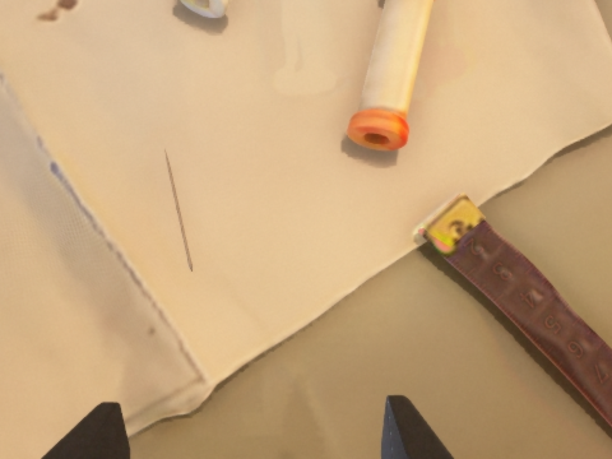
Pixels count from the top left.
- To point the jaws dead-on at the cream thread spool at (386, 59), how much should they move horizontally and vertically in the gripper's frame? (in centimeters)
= right 3.4, up 3.0
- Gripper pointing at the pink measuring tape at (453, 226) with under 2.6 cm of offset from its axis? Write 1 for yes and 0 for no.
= 0
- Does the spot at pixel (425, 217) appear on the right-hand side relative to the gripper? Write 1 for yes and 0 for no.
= 1
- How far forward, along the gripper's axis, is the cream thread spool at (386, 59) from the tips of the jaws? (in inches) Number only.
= 4.3
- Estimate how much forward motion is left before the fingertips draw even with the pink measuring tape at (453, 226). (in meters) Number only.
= 0.087
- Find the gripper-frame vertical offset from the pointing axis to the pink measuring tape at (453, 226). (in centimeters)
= down 1.4
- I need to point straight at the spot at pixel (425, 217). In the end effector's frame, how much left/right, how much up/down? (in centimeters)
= right 4.7, down 1.4
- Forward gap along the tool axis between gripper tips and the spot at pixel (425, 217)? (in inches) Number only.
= 3.6
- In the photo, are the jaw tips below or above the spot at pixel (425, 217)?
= below
